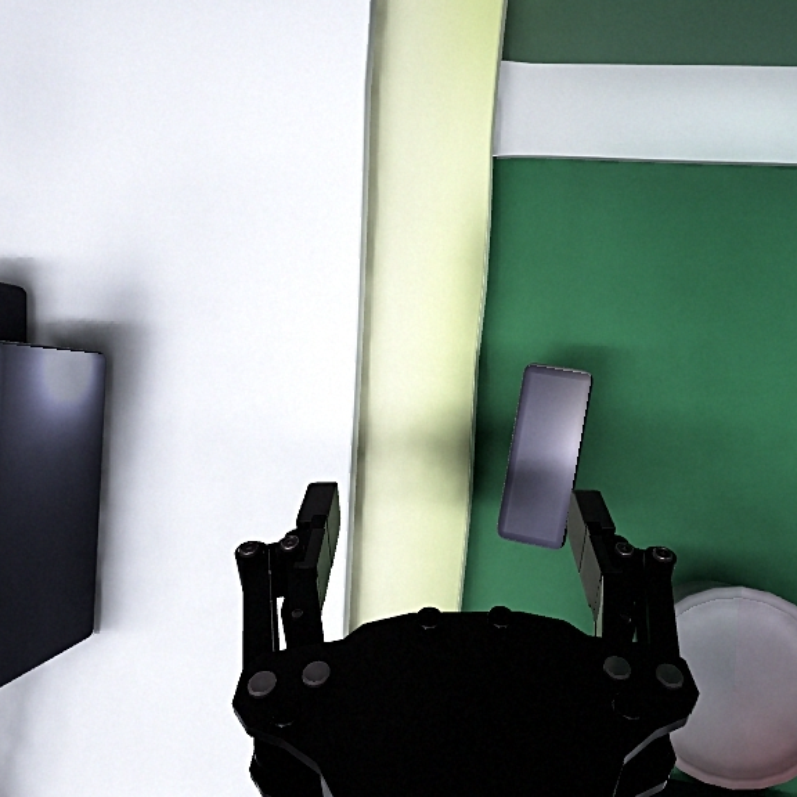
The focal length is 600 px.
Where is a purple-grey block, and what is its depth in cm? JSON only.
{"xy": [537, 417], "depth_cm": 24.0}
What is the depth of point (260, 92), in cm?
27.8
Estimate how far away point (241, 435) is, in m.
0.281
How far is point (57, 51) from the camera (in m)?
0.287
